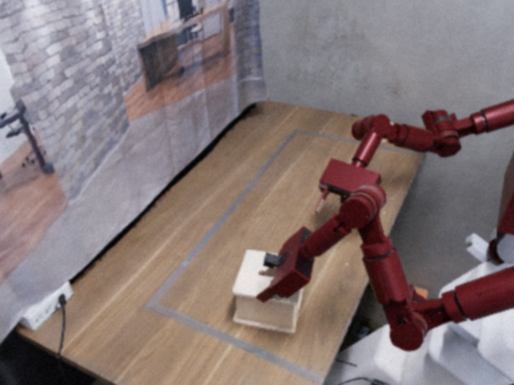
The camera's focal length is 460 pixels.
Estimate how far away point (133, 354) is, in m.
1.048
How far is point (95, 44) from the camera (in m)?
1.045
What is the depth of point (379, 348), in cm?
154.3
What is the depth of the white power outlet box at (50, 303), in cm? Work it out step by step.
Actual size ≈ 14.4 cm
Edges: (26, 325), (71, 286)
Apparent size = √((71 - 26)² + (325 - 286)²) = 60 px
Depth = focal length × actual size / apparent size = 460 × 14.4 / 60 = 110.4 cm
